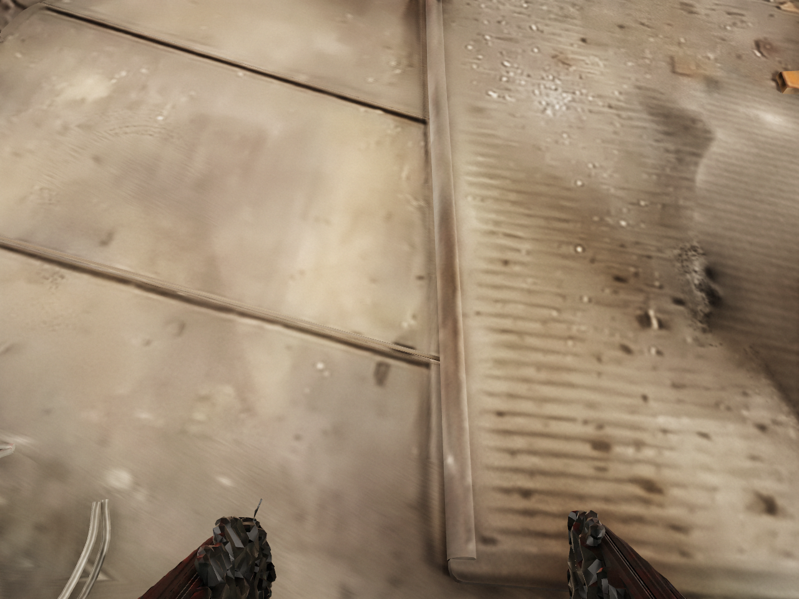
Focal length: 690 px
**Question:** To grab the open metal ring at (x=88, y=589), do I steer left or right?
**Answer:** Left

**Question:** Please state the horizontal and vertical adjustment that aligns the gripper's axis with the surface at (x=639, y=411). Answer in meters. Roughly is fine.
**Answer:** Right by 0.08 meters and down by 0.07 meters

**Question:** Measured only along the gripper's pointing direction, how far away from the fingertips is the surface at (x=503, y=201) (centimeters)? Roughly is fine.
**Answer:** Approx. 23 centimeters

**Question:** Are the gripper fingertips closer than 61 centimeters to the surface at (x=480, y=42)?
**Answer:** Yes

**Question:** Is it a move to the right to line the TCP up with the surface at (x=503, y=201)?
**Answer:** Yes

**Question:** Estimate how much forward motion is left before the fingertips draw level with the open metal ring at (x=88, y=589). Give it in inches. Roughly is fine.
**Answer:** Approx. 2 inches

